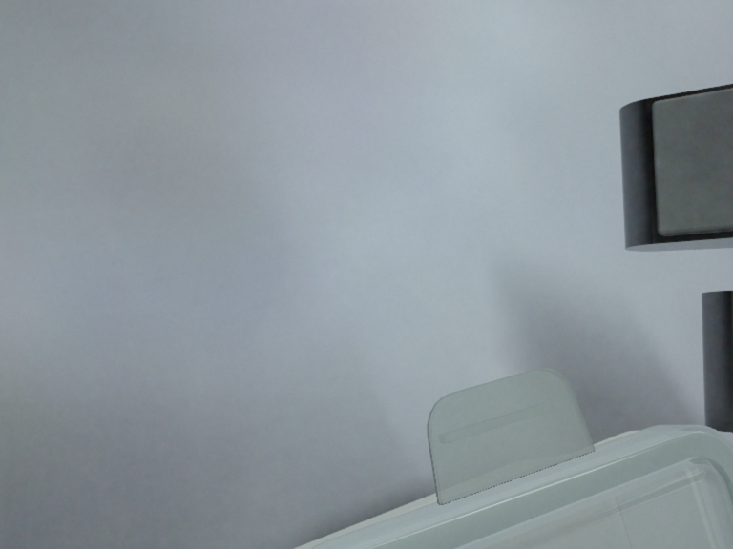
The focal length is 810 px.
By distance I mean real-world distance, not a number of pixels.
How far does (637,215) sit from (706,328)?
3.1 cm

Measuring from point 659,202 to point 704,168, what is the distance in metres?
0.01

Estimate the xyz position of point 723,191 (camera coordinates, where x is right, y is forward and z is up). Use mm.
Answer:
(65, 148, 15)

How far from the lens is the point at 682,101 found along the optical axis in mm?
153

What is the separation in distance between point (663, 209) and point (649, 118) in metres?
0.02

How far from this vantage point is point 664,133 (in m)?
0.15

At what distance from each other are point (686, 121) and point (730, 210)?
1.9 cm

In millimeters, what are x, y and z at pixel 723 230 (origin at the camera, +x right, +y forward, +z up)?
(65, 148, 8)

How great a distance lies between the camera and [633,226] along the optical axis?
0.527 ft

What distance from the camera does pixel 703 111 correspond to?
15.1 centimetres

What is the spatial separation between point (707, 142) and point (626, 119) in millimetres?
18

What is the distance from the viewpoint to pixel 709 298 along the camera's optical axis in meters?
0.17

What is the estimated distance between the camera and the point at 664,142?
6.08 inches

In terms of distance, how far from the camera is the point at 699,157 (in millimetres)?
151

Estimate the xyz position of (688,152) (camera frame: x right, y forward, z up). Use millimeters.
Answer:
(60, 152, 23)

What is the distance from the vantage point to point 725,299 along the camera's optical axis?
166 mm

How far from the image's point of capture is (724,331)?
166 millimetres
